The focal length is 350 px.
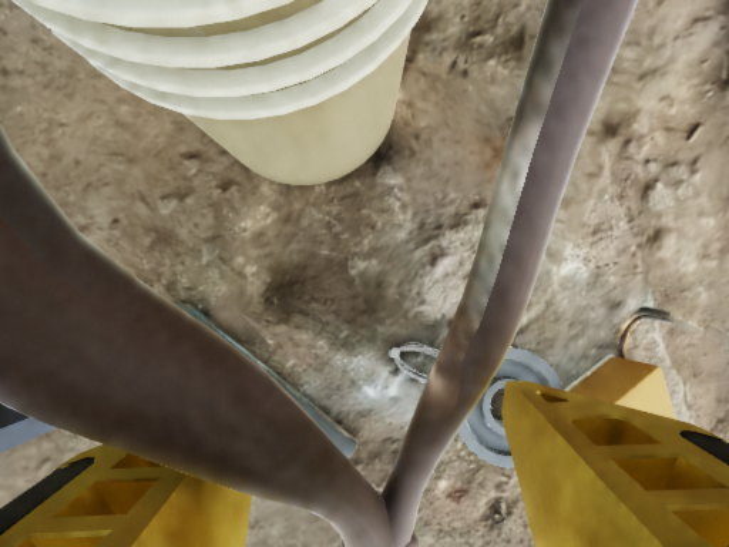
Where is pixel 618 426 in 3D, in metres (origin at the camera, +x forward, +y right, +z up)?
(0.068, 0.049, -0.030)

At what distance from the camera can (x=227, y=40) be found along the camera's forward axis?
0.162m

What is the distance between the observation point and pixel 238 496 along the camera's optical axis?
78mm

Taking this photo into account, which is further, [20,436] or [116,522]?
[20,436]

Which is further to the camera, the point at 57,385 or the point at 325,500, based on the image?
the point at 325,500

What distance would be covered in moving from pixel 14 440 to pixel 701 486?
0.508m

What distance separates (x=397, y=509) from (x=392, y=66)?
0.289 meters

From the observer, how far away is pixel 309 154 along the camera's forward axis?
0.324 metres

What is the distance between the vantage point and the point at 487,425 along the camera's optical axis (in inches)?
14.71

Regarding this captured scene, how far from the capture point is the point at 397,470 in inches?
3.62

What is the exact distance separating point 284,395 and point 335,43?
19.3cm

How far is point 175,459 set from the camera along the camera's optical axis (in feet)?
0.150

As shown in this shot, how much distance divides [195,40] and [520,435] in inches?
7.98

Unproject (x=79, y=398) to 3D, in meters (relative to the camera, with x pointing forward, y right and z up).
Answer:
(0.036, -0.029, -0.013)

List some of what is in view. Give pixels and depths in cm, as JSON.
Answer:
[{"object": "brownish pliers", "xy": [57, 294], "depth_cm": 3.3}]

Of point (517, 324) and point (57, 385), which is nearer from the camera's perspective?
point (57, 385)

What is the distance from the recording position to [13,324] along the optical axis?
0.031m

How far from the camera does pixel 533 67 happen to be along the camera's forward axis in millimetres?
51
